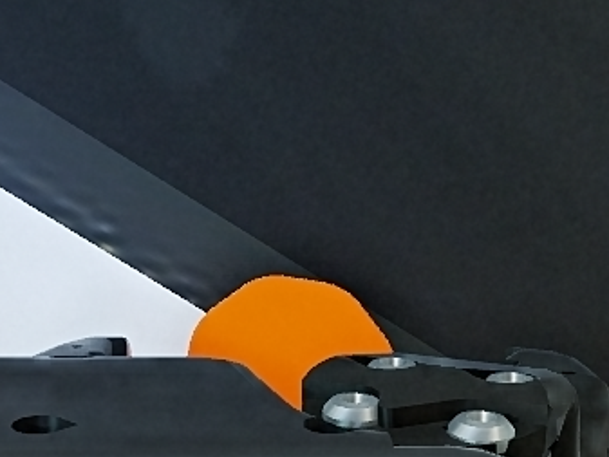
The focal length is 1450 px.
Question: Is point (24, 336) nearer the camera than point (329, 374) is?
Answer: No.

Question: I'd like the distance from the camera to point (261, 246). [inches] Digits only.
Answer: 9.2

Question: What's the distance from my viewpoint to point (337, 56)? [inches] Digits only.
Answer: 9.5

